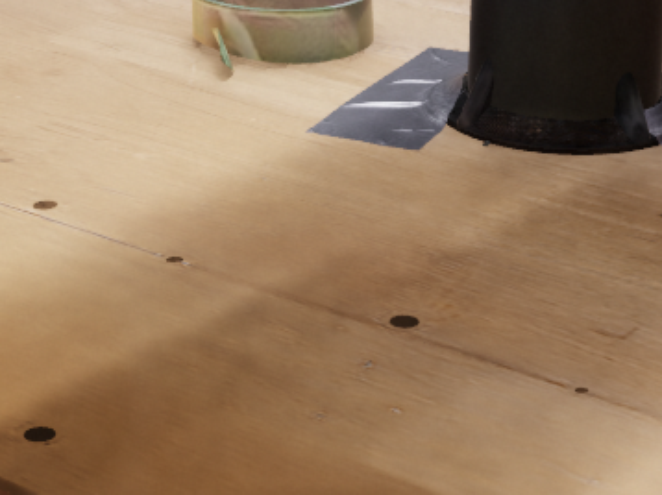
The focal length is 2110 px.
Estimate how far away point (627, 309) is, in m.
0.686
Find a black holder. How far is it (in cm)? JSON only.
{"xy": [548, 91], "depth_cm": 82.7}
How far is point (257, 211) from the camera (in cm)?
76.4
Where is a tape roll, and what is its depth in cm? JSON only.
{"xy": [322, 26], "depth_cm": 92.0}
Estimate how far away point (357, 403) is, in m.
0.623
